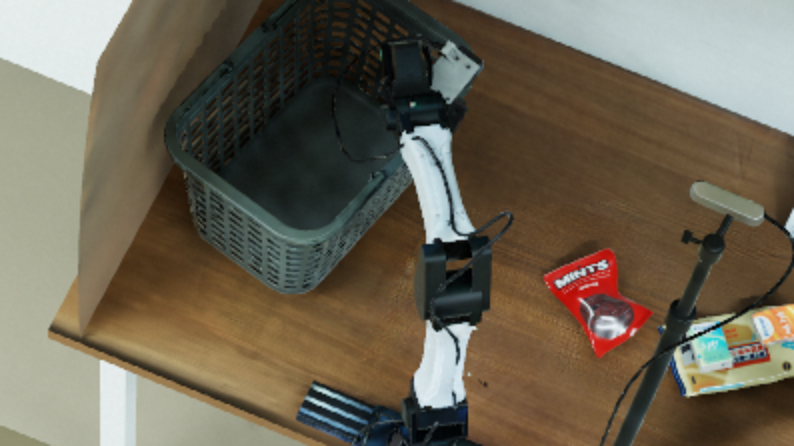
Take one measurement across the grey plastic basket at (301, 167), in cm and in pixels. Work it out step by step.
Real size ≈ 46.8 cm
Opposite edges: (206, 241), (418, 8)
Size in the image = √((418 − 206)² + (241 − 8)²) = 315 px
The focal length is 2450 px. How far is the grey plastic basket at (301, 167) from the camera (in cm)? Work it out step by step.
Distance from the camera = focal length × real size / size in the image = 2450 × 46.8 / 315 = 364.0 cm
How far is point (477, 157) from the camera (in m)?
3.85
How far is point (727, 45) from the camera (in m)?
3.82
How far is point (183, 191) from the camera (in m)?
3.75
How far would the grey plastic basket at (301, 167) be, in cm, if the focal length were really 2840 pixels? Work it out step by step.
Distance from the camera = focal length × real size / size in the image = 2840 × 46.8 / 315 = 421.9 cm
